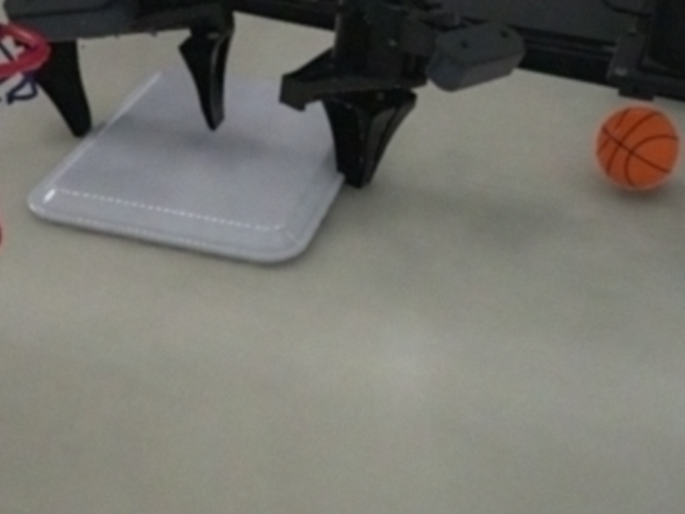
- the orange ball at (649,133) camera depth: 34.3 inches
- closer: the spot at (240,11) or the spot at (230,152): the spot at (230,152)
- farther object (the spot at (668,25) | the spot at (332,118)): the spot at (668,25)
- the spot at (123,224) depth estimate: 31.7 inches
